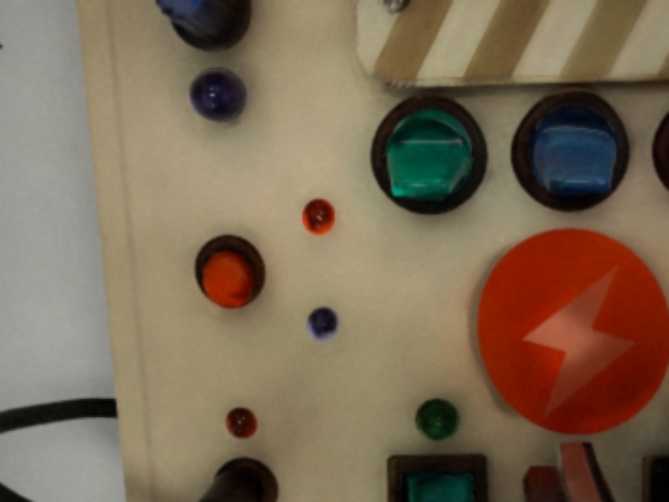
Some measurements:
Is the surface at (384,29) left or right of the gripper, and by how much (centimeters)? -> 5.0 centimeters to the left
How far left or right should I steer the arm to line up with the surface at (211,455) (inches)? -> 3.5 inches to the left
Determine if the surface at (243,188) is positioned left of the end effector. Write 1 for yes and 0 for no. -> 1
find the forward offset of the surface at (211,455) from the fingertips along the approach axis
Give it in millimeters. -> About 10 millimeters
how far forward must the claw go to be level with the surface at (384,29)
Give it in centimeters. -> About 0.6 centimeters
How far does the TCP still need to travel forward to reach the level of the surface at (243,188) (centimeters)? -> About 1.0 centimeters
